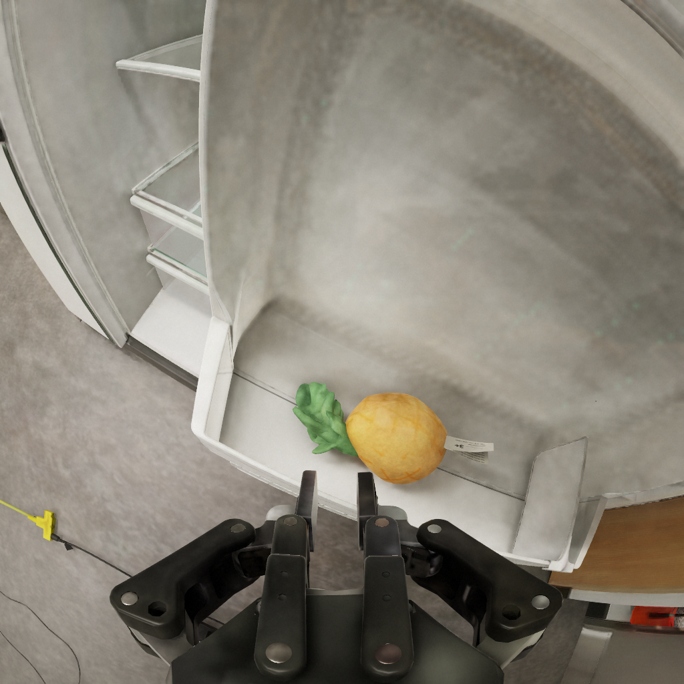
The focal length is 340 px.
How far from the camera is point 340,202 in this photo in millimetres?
227

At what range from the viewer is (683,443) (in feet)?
0.629

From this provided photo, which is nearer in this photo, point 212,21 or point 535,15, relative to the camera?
point 535,15

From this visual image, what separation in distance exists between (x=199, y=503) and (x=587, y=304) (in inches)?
45.70

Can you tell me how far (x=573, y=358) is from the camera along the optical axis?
252mm

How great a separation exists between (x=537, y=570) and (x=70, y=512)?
1.944m

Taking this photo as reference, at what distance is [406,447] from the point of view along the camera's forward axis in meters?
0.258

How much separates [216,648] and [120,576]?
124.3cm

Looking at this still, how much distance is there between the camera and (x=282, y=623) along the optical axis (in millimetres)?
61

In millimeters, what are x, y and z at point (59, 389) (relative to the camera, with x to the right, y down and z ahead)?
(-1095, 185, 964)

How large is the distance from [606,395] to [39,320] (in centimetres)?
177.1

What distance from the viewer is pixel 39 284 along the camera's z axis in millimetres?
1095

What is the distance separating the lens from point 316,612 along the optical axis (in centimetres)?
7.0

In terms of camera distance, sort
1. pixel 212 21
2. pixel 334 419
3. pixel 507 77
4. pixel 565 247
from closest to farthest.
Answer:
pixel 212 21 < pixel 507 77 < pixel 565 247 < pixel 334 419

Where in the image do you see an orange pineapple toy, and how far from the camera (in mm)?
(383,428), 263 mm

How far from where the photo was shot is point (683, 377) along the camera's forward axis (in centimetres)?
20.0

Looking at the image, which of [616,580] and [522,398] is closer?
[522,398]

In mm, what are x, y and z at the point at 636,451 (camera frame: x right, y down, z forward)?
(317, 118, 248)
